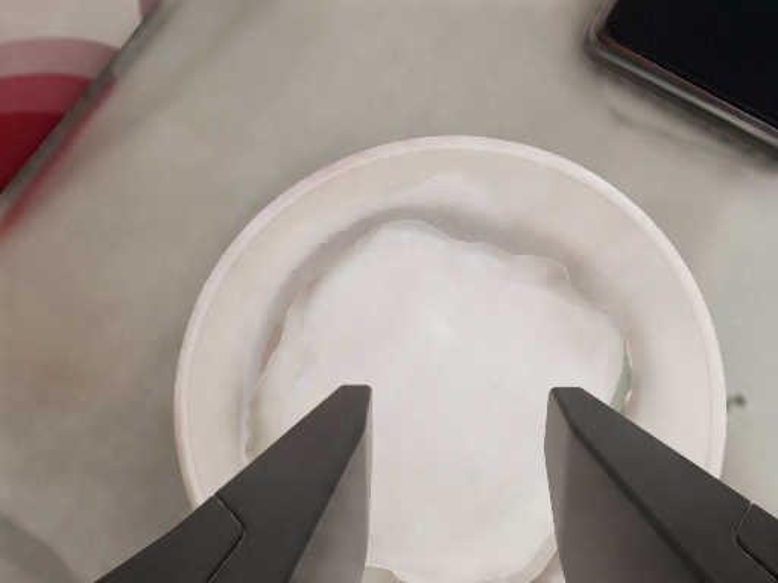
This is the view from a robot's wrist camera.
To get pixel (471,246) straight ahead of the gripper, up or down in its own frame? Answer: Go down.
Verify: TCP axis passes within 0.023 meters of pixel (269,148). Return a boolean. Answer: false
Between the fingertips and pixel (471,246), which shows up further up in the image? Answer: In the image, pixel (471,246) appears further up.
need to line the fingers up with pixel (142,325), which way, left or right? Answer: I'm going with left.
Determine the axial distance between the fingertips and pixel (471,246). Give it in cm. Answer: 10.4 centimeters.
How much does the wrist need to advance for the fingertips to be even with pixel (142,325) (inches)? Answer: 5.1 inches from the fingertips.
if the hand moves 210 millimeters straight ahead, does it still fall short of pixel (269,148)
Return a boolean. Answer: false
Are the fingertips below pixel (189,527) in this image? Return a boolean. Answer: False.
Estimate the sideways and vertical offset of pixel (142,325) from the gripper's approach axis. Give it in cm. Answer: It's 8.8 centimeters to the left and 4.8 centimeters down.
